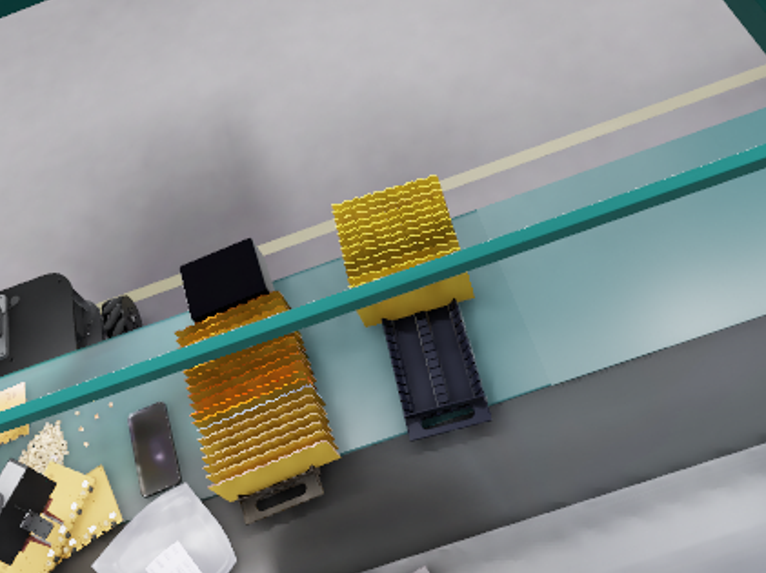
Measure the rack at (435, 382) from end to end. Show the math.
True span ≈ 21.9 cm
Opposite edges: (420, 311), (451, 430)
Apparent span = √((451 − 420)² + (430 − 311)²) = 123 px
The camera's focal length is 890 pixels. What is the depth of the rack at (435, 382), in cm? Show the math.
Distance from the camera = focal length × true span ÷ apparent span = 890 × 21.9 ÷ 123 = 158.5 cm
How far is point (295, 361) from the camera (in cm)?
153.3
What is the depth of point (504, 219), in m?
1.679
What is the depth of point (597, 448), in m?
1.411
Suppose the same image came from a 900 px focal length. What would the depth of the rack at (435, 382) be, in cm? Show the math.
Distance from the camera = focal length × true span ÷ apparent span = 900 × 21.9 ÷ 123 = 160.2 cm
